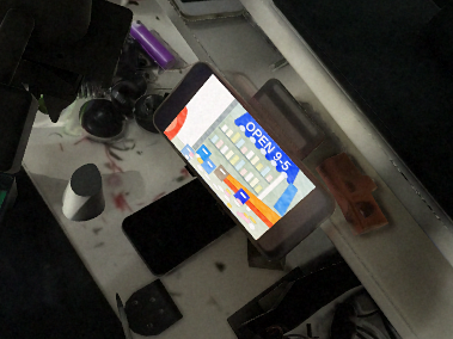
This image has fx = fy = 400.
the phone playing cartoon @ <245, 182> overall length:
16.6 cm
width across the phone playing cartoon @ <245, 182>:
7.7 cm
